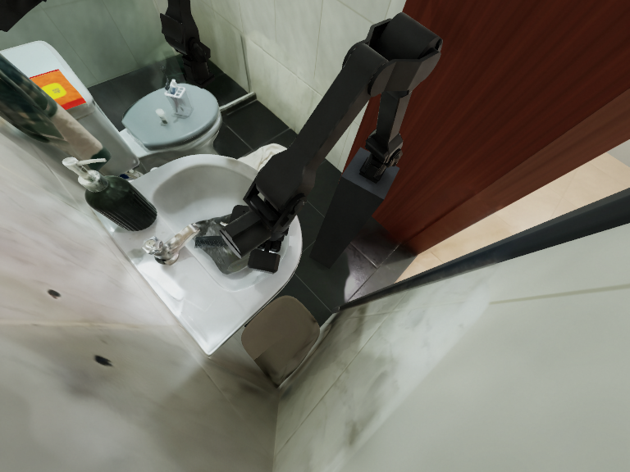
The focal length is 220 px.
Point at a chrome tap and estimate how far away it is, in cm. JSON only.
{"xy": [165, 254], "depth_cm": 45.8}
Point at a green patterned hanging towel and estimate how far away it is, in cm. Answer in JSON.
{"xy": [8, 101], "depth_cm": 41.4}
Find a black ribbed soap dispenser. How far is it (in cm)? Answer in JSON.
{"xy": [129, 208], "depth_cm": 43.3}
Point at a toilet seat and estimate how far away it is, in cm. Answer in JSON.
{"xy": [211, 126], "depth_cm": 114.3}
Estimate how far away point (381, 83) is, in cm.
27.2
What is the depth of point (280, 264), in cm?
51.8
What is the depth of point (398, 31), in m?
0.28
